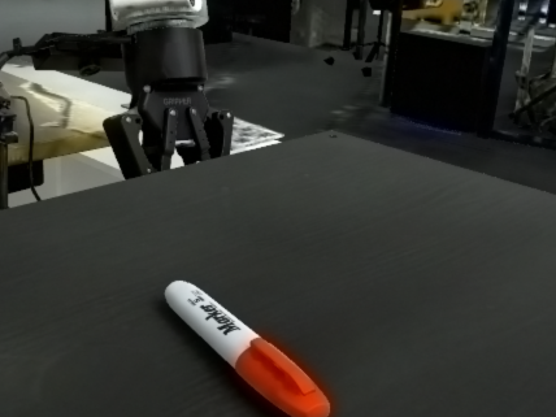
**Question:** Can you tell how far the point at (216, 199) is from the camera?
**Answer:** Roughly 59.0 cm.

**Question:** Give me the depth of the white marker at (186, 302).
**Answer:** Roughly 40.5 cm from the viewpoint.

**Question:** Report the depth value at the point at (311, 246).
**Answer:** Roughly 51.8 cm.

**Question:** Between the point at (177, 298) and the point at (221, 404), which is nearer the lens?
**Answer:** The point at (221, 404) is nearer.

**Question:** Compute the depth of the point at (502, 313) in camera coordinates.
**Answer:** Somewhere near 44.5 cm.

**Question:** Tell me how far it is between the point at (177, 298) and the white marker at (186, 302).
**Answer:** About 0.8 cm apart.

**Question:** please estimate depth for the point at (485, 243)
**Answer:** Around 54.1 cm.

**Question:** Now find how far the point at (139, 14) is from the point at (216, 199).
**Answer:** Close to 17.7 cm.

